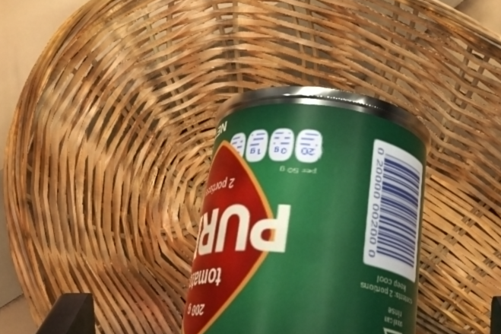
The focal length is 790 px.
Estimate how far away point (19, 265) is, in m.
0.215
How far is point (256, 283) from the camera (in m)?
0.199
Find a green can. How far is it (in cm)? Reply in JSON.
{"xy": [326, 173], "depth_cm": 20.9}
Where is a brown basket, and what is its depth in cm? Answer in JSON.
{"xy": [143, 328], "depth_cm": 24.0}
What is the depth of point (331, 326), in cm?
19.4
